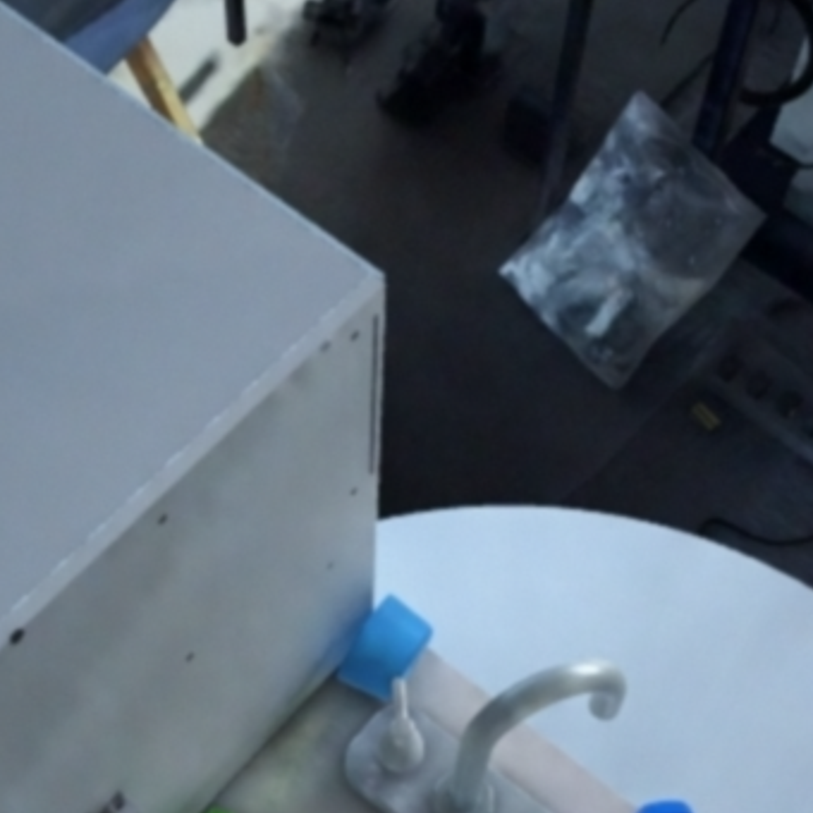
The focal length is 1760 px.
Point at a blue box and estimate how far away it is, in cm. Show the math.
Position in the image: (388, 656)
Edges: (361, 688), (413, 610)
Size in the image = √((413 − 361)² + (688 − 610)²) = 94 px
Actual size ≈ 5.8 cm
Distance = focal length × actual size / size in the image = 1760 × 5.8 / 94 = 108.6 cm
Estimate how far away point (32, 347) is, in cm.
77.2
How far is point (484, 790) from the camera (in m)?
1.069
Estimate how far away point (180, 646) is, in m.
0.871
